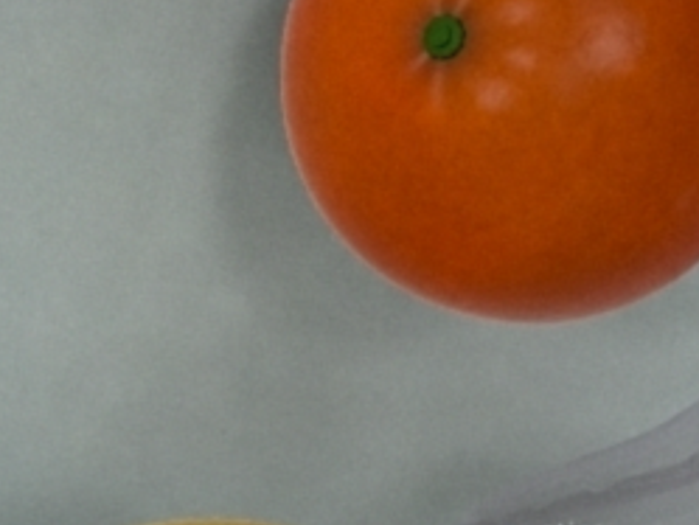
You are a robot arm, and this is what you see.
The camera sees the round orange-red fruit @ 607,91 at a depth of 6.8in.
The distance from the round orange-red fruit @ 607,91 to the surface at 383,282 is 4.4in.
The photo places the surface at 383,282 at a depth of 10.9in.
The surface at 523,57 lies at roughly 6.8in from the camera.
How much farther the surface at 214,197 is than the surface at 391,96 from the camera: 2.8in.
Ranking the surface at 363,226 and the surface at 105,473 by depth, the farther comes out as the surface at 105,473.
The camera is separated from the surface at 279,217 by 10.2in.
